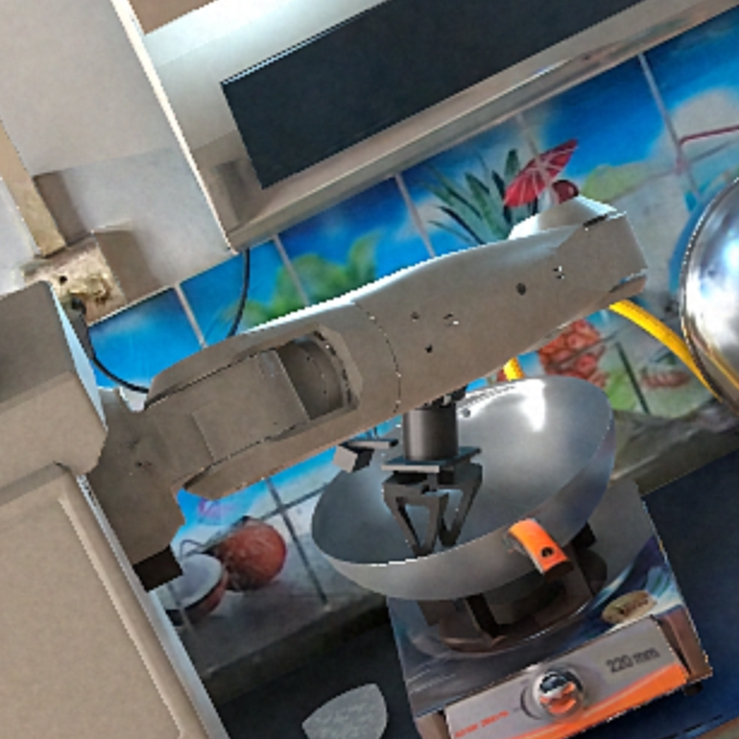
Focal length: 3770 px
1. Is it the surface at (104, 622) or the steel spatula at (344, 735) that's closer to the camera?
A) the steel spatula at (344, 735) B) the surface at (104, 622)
B
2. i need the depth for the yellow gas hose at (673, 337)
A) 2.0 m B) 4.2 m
B
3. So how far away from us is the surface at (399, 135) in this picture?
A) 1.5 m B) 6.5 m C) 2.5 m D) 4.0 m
D
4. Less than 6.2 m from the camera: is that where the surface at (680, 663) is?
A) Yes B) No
A
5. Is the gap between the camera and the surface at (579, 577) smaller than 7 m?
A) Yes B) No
A
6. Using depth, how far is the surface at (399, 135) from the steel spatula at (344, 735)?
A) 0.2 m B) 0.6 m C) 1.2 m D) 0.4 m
B
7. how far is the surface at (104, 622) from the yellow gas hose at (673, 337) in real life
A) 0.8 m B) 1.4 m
B
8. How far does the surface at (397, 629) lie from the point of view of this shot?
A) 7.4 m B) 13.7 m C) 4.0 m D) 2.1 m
C
